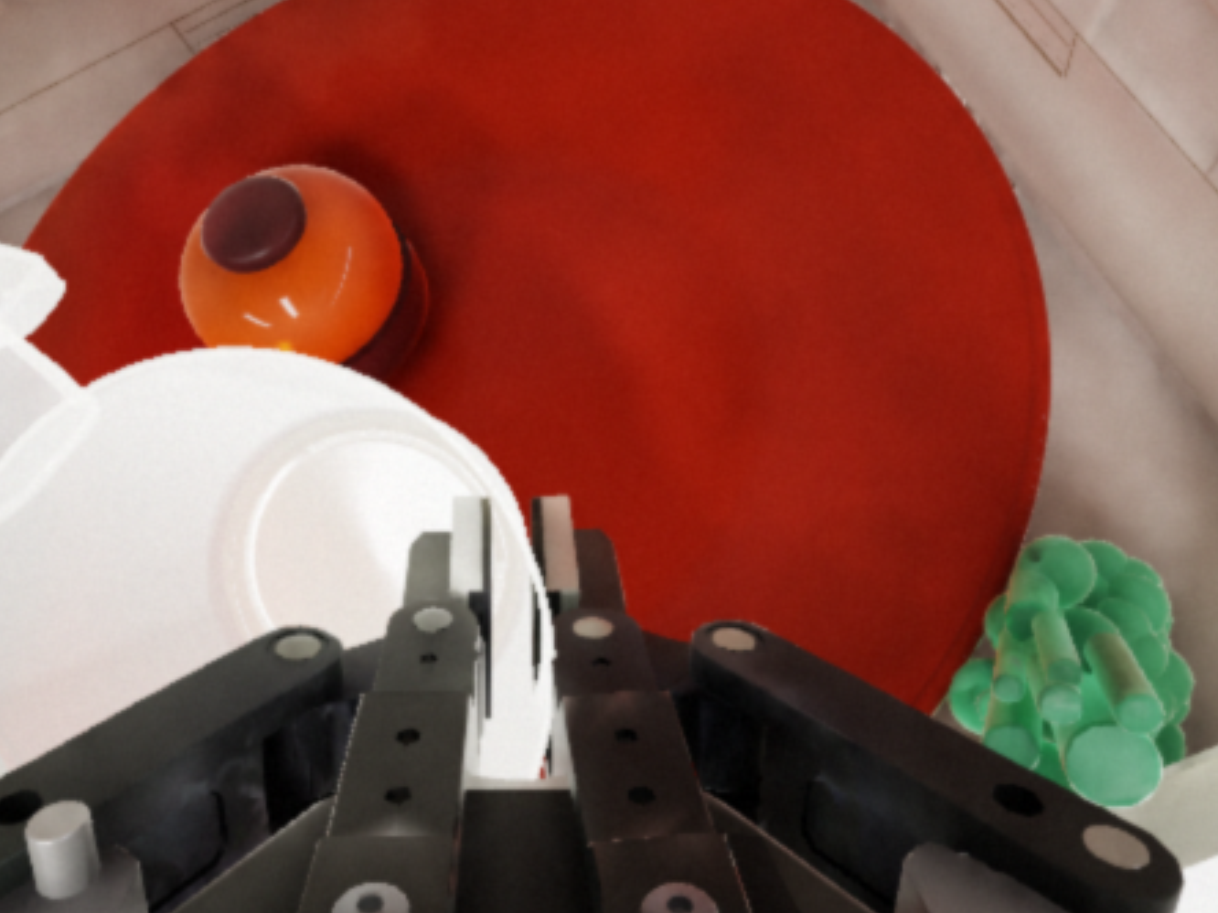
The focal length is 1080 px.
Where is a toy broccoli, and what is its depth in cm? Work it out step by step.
Location: (1101, 610)
Opposite edges: (984, 611), (1185, 716)
Span in pixels = √((1185 - 984)² + (716 - 611)²) = 227 px
True span ≈ 4.0 cm
Distance = focal length × true span / span in pixels = 1080 × 4.0 / 227 = 19.0 cm
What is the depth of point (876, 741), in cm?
11.8
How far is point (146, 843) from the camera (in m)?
0.12
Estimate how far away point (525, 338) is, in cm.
26.8
